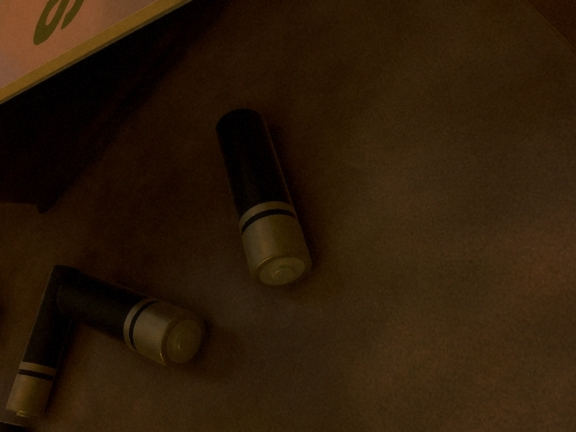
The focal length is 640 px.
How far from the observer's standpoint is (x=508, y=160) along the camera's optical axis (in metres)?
0.133

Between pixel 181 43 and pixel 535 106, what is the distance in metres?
0.128

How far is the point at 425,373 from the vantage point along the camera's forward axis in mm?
124

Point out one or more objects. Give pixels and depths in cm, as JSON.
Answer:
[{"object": "small battery", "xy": [28, 393], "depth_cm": 18.1}]

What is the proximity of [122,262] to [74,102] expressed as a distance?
56mm

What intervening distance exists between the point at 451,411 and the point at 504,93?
68mm

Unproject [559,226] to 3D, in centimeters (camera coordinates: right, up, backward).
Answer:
(5.1, -0.2, -12.1)

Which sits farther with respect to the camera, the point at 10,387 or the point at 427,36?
the point at 10,387

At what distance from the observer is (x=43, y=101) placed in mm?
199

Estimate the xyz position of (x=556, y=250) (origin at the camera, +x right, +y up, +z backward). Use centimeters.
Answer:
(5.0, -0.6, -12.0)

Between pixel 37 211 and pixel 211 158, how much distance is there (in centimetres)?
8.2

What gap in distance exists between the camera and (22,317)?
0.699 ft

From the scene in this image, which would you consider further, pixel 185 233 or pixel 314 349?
pixel 185 233

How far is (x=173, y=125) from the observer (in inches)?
8.18

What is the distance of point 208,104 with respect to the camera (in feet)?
0.661

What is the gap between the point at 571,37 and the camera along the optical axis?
807 mm

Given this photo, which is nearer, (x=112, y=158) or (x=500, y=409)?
(x=500, y=409)

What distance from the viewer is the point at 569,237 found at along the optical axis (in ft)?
0.391
